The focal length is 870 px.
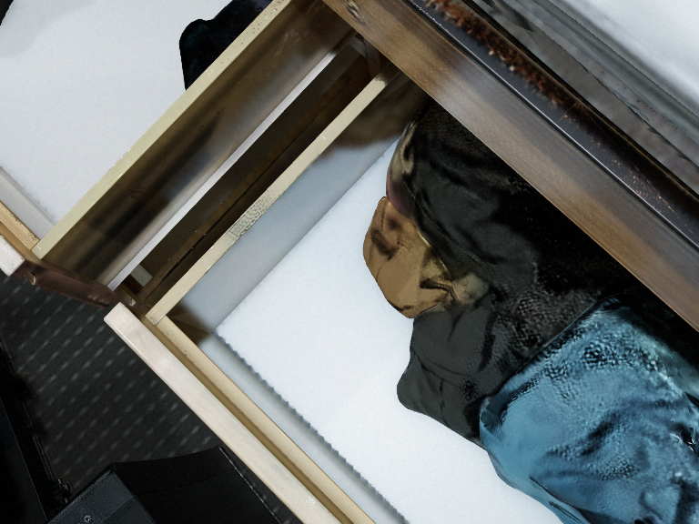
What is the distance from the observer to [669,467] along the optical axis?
653 millimetres

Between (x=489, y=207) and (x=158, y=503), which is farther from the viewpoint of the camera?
(x=158, y=503)

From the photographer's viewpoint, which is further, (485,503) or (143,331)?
(485,503)

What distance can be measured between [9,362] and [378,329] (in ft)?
2.787

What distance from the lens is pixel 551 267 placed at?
2.418 ft

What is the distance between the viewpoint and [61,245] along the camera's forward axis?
0.717 metres

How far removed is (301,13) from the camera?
76.0 cm

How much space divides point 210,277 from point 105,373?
0.771 meters

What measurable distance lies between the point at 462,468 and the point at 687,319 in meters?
0.328

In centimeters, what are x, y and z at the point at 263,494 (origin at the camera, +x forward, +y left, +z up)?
(133.9, 13.3, -36.0)

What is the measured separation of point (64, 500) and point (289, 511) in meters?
0.352

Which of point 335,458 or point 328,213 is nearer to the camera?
point 335,458

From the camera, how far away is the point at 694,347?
27.45 inches

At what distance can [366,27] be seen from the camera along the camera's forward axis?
0.545 meters

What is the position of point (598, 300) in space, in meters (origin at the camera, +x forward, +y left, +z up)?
(0.722, -0.207, -0.032)

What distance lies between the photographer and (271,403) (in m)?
0.741

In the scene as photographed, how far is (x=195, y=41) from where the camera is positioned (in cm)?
78.8

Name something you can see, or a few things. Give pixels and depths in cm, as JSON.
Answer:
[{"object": "brown cloth", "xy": [420, 266], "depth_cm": 78.7}]
